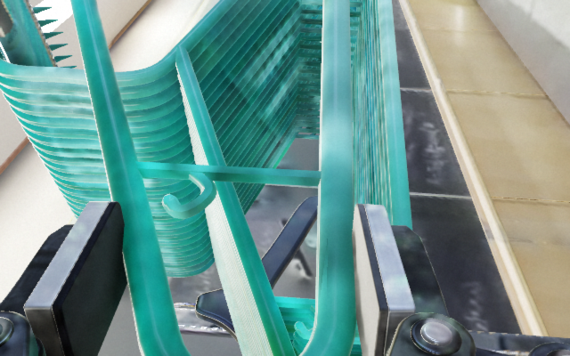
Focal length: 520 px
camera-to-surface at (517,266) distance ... 1835 mm
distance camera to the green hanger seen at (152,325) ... 109 mm
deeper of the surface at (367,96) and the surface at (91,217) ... the surface at (367,96)
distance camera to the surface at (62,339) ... 92 mm
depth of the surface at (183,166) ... 136 mm
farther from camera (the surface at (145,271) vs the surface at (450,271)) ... the surface at (450,271)
